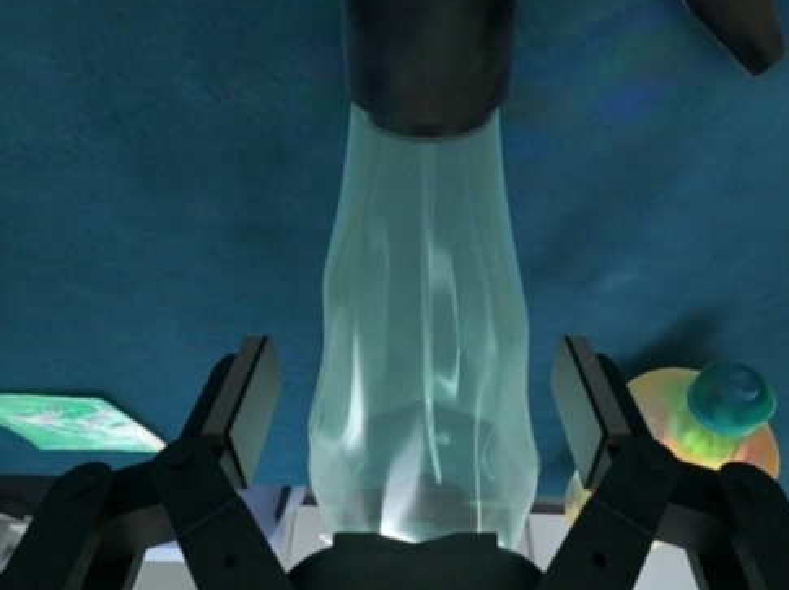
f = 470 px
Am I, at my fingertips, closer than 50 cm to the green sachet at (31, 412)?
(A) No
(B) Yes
(B)
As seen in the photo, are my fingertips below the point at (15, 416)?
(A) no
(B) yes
(A)
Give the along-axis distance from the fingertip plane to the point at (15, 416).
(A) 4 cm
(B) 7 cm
(B)
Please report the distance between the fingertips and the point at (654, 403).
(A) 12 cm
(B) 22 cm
(A)
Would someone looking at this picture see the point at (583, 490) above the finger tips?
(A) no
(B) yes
(A)
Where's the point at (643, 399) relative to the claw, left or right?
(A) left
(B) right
(B)
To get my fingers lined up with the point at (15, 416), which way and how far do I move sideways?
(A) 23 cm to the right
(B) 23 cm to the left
(B)
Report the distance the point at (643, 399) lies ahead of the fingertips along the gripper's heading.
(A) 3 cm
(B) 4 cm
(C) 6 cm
(A)
